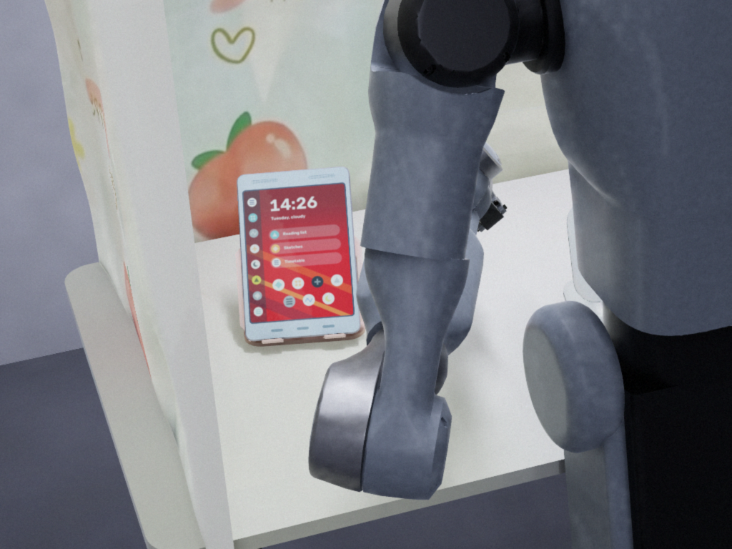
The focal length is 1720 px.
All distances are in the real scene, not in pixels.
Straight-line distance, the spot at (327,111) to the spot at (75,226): 1.15m.
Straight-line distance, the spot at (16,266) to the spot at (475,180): 2.04m.
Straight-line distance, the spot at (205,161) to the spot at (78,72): 0.28m.
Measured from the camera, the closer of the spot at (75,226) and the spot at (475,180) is the spot at (475,180).
